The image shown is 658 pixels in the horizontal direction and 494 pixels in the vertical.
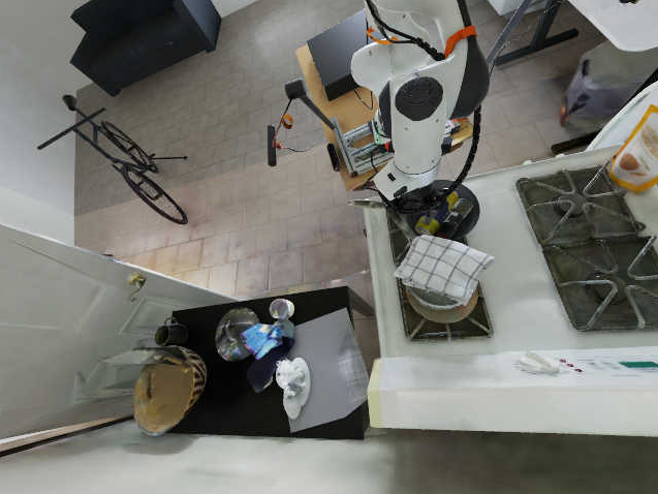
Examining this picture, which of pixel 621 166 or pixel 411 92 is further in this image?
pixel 621 166

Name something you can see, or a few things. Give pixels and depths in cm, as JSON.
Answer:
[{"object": "patterned bowl", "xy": [163, 405], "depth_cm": 93.9}, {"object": "grey mat", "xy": [340, 356], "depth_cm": 87.6}, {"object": "grate", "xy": [561, 222], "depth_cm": 62.9}, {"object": "white checkered towel", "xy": [445, 261], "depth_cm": 54.3}]

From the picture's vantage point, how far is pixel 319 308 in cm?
96.5

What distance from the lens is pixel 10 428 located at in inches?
36.21

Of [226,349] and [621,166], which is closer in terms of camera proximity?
[621,166]

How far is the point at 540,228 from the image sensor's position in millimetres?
685

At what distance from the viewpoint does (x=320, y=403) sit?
84.2 cm

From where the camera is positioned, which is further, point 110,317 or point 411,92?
point 110,317

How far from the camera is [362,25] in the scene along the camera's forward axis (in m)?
1.372

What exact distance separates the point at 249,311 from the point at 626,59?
241.5cm

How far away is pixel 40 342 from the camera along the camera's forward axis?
3.017 feet

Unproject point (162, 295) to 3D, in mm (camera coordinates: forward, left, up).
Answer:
(1271, 882, -257)

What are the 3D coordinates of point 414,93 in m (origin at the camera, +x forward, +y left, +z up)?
(0.356, -0.128, 0.228)

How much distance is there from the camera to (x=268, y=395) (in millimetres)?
910

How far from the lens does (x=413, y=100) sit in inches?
13.91

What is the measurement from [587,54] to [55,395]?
10.593ft

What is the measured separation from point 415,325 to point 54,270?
51.06 inches

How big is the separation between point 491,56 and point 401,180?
918 millimetres
